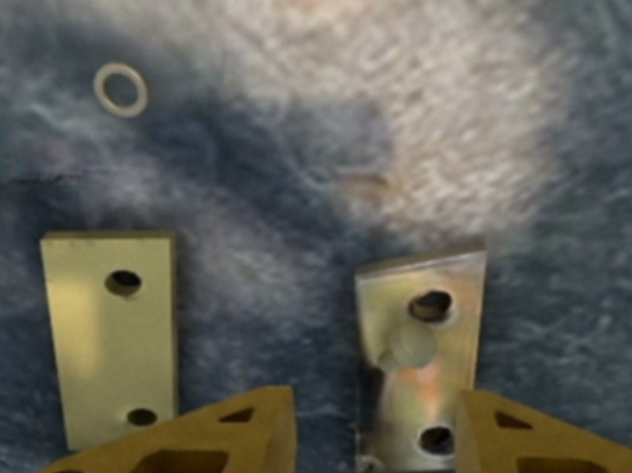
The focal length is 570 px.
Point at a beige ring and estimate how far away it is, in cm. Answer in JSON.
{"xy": [130, 68], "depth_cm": 10.0}
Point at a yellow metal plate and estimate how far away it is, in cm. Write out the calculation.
Position in the image: (135, 344)
Edges: (54, 340), (178, 338)
Size in pixels = sqrt((178 - 54)^2 + (340 - 338)^2) = 124 px
Physical size ≈ 2.8 cm
Distance from the camera = focal length * physical size / size in pixels = 570 * 2.8 / 124 = 12.9 cm
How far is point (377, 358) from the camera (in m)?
0.12
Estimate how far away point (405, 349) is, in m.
0.11
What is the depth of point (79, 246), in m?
0.12
